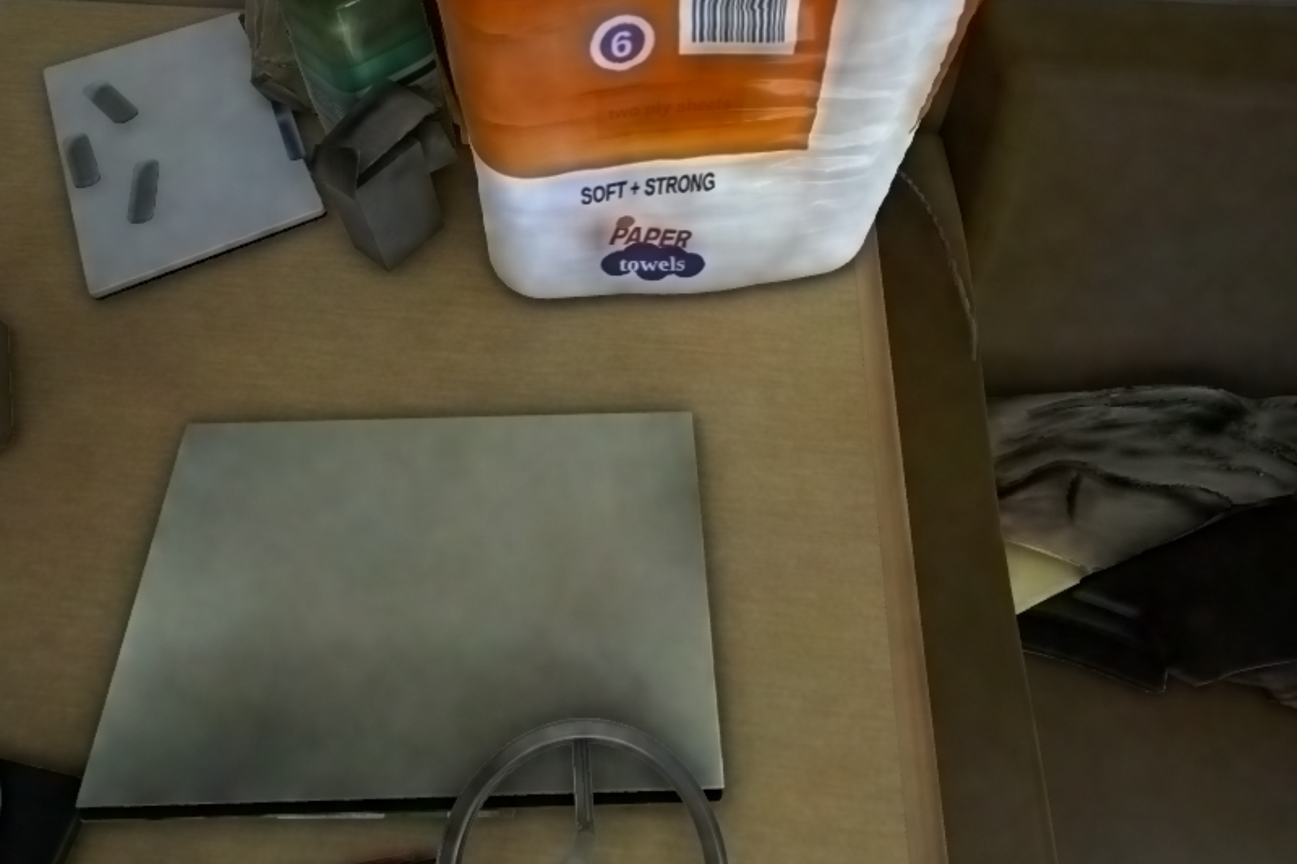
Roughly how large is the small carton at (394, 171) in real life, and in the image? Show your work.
Physical span ≈ 11.7 cm
Edges: (342, 119), (444, 221)
Apparent span = sqrt((444 - 342)^2 + (221 - 119)^2) = 144 px
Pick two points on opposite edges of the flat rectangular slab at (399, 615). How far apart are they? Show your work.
Physical span ≈ 34.5 cm
Edges: (128, 623), (708, 606)
Apparent span = sqrt((708 - 128)^2 + (623 - 606)^2) = 580 px
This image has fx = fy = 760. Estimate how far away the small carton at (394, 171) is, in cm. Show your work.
Depth = focal length * physical span / apparent span = 760 * 11.7 / 144 = 61.8 cm
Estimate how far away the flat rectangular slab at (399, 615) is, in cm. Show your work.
Depth = focal length * physical span / apparent span = 760 * 34.5 / 580 = 45.2 cm
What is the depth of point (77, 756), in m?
0.433
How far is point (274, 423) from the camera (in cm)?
51.9
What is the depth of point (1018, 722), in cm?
51.2
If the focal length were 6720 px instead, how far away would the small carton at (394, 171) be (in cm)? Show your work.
Depth = focal length * physical span / apparent span = 6720 * 11.7 / 144 = 546.0 cm
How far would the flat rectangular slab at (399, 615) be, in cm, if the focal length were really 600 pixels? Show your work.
Depth = focal length * physical span / apparent span = 600 * 34.5 / 580 = 35.7 cm
